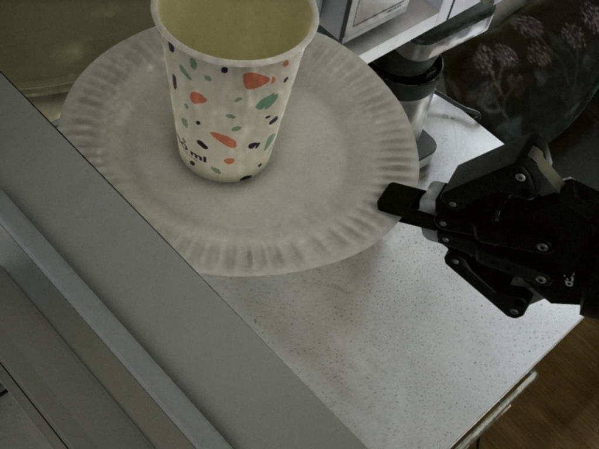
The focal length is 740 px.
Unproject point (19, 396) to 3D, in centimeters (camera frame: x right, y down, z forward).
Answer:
(-15.7, 9.6, 41.6)

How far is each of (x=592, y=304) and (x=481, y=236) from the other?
0.067 m

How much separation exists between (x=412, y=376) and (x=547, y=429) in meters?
1.155

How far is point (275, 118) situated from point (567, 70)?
159.9 cm

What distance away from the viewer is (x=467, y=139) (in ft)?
4.500

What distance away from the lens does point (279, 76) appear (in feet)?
1.290

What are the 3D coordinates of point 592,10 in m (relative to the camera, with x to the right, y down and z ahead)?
(0.759, -0.555, 1.925)

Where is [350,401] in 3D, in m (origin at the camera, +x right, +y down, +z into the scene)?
(0.071, 0.248, 1.038)

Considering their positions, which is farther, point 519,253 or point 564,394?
point 564,394

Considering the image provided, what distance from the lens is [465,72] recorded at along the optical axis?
1.712 m

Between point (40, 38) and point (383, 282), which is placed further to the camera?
point (383, 282)

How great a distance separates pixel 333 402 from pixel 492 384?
9.41 inches

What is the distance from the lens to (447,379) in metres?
1.079

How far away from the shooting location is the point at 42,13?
58.4cm

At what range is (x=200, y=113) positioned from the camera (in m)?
0.410

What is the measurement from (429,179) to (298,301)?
0.350 metres

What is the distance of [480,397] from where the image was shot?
1.068 metres

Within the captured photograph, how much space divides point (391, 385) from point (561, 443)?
1186 millimetres

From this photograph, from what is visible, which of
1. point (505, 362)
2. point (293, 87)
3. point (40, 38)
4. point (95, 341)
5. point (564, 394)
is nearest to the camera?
point (95, 341)

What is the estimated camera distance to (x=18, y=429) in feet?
3.139

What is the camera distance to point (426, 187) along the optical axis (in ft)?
4.229

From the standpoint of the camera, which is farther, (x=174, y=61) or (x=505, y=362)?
(x=505, y=362)

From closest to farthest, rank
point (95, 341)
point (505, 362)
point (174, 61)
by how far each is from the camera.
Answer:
point (95, 341), point (174, 61), point (505, 362)
